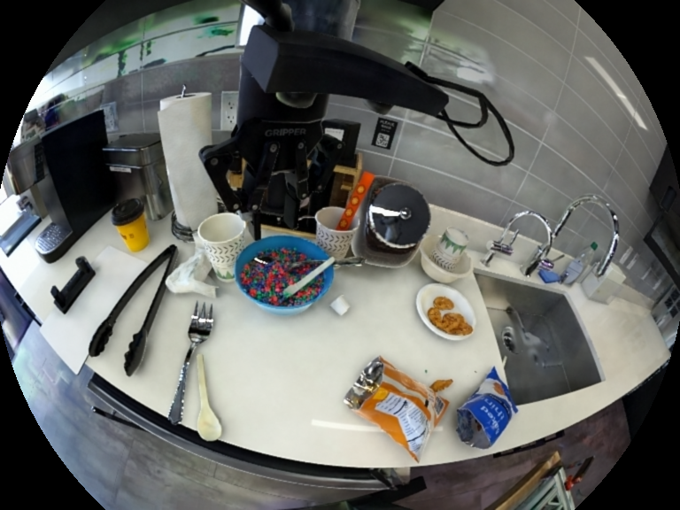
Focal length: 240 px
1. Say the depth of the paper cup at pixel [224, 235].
Roughly 43.3 cm.
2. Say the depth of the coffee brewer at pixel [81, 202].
Roughly 37.5 cm.
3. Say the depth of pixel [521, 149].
Roughly 47.3 cm.
